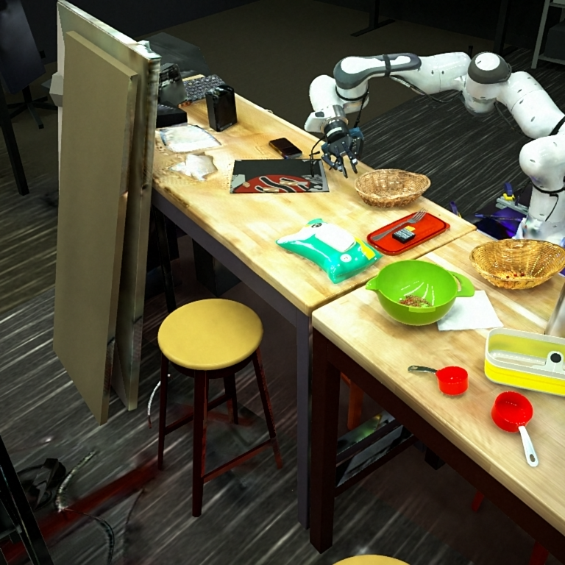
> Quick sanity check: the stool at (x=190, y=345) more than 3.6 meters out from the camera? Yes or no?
No.
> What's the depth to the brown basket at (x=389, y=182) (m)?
Approx. 2.09 meters.
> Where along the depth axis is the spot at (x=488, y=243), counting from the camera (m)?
Approx. 1.74 meters.
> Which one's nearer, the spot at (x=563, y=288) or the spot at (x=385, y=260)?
The spot at (x=563, y=288).
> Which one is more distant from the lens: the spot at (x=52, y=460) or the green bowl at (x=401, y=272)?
The spot at (x=52, y=460).
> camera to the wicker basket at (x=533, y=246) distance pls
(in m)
Approx. 1.75 meters.
